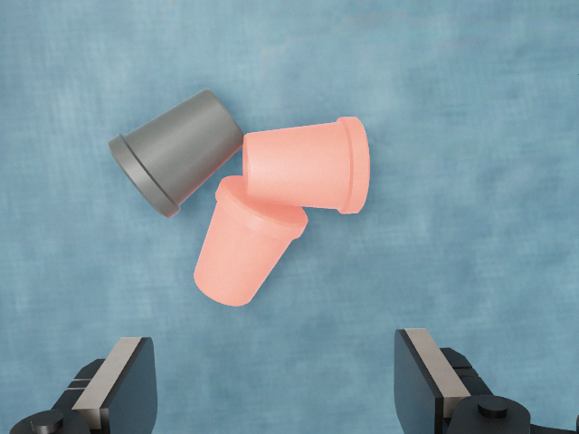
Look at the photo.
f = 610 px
Query: What's the distance between the gripper's fingertips and the dark grey tapered container at column 196, row 131?
Result: about 7.2 centimeters
Query: To aim at pixel column 251, row 279, where should the TCP go, across and up or down?
Result: 0.7 centimeters left / 1.1 centimeters up
Query: you need to point at pixel column 282, row 143 - up or down in your camera picture?
Result: up
Query: Sideways distance, fingertips to pixel column 271, row 199?
Result: 0.1 centimeters left
Query: Along the approach axis, how far is pixel column 282, row 143 ahead of the jaws?
Result: about 3.8 centimeters
Query: Could you tell me how far to the left or right pixel column 282, row 143 is from the fingers?
Result: 0.2 centimeters right
